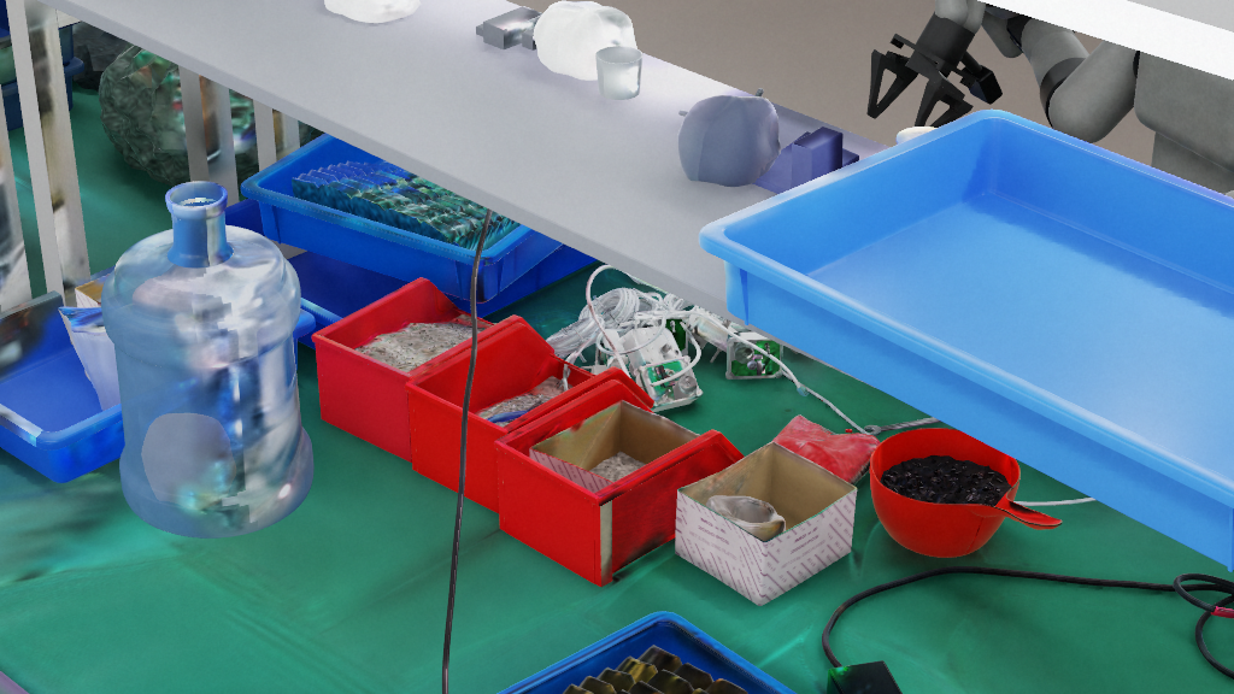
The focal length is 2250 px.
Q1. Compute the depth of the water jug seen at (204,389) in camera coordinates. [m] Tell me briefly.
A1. Around 2.34 metres.

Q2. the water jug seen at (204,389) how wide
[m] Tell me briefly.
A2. Around 0.19 metres across.

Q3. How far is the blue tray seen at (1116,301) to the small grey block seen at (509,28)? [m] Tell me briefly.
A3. About 0.77 metres, straight-line.

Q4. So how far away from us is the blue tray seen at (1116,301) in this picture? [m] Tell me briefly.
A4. 1.89 metres, roughly.

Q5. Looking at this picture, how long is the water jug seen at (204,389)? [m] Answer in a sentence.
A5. I'd guess 0.38 metres.

